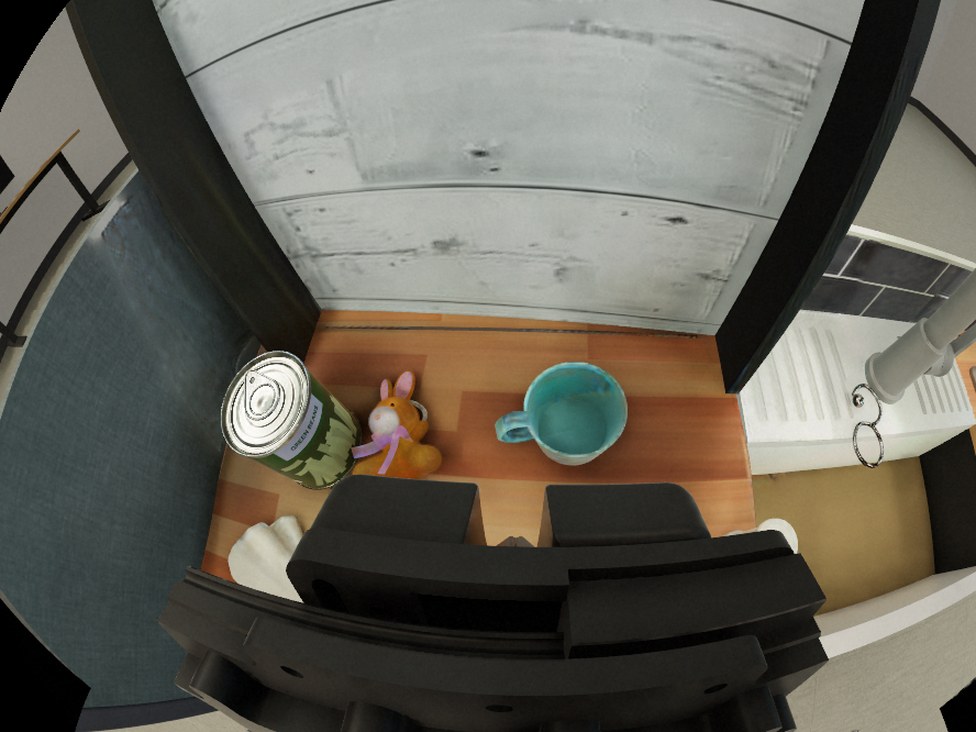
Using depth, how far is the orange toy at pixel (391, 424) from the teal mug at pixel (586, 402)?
Best guess: 5 inches.
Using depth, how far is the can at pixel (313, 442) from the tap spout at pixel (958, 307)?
Best guess: 17 inches.
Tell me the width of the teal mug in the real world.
About 2 inches, judging by the image.
